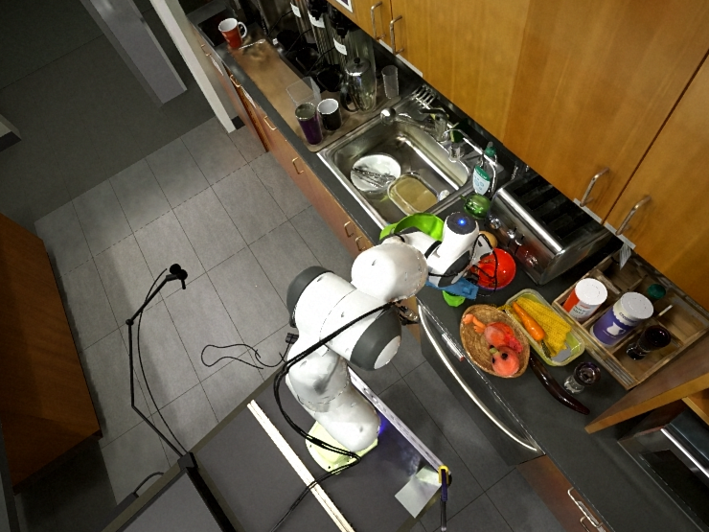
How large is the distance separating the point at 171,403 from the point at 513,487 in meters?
1.729

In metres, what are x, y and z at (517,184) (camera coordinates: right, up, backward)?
(0.495, 0.247, -1.322)

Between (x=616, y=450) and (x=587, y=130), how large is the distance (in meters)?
0.844

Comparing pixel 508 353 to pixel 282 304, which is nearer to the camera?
pixel 508 353

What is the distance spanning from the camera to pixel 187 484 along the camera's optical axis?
121.1 centimetres

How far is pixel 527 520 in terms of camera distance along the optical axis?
5.959 ft

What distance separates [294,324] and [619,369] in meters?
0.929

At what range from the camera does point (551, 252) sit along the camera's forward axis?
1.228 m

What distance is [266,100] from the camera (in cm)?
200.3

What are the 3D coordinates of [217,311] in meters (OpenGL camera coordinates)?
(-0.795, -0.262, -2.521)

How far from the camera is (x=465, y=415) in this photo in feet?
6.702

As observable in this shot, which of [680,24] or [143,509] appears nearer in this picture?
[680,24]

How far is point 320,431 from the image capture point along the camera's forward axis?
3.931ft

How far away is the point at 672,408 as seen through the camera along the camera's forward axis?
3.312ft

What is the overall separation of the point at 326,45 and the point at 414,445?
1599mm

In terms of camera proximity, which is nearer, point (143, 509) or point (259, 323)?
point (143, 509)

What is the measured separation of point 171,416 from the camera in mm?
2276
